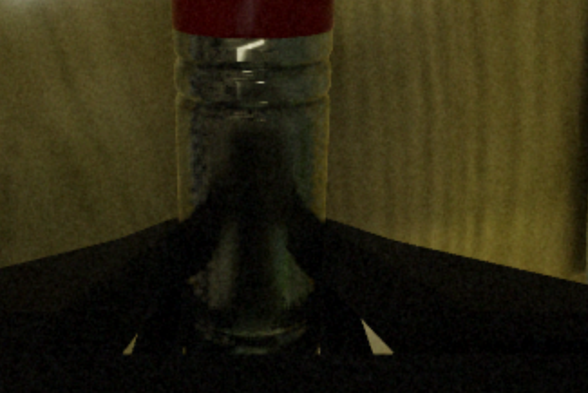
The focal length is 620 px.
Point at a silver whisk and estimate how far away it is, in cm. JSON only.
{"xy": [236, 287], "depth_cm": 10.1}
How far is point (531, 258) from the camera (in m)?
0.191
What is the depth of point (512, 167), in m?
0.180
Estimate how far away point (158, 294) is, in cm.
8.9
